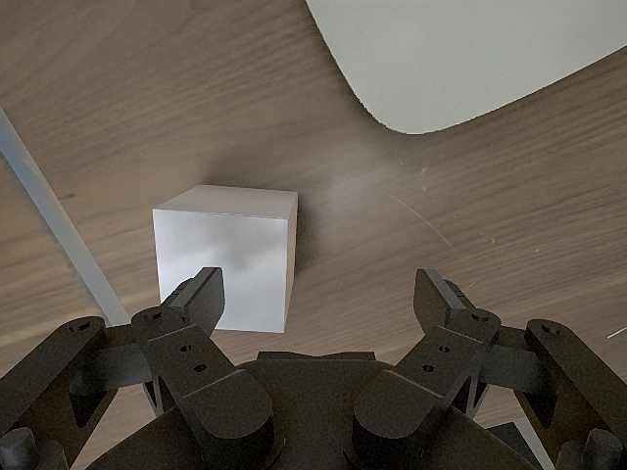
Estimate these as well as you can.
Distance of point (320, 145) from the lens? Measure in inches. Answer in JSON.
Answer: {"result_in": 8.5}
What is the depth value of point (372, 258)? Measure in inches. Answer in JSON.
Answer: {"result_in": 9.5}
Measure the straight-line distance from point (260, 140) to point (34, 143). Measure in inches. Answer in JSON.
Answer: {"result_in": 5.6}
how far is it point (562, 366) to point (369, 388)
Measure in inches. Answer in JSON.
Answer: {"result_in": 2.1}
How far from the camera would you say point (369, 388) is? Measure in inches. Answer in JSON.
Answer: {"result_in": 2.5}
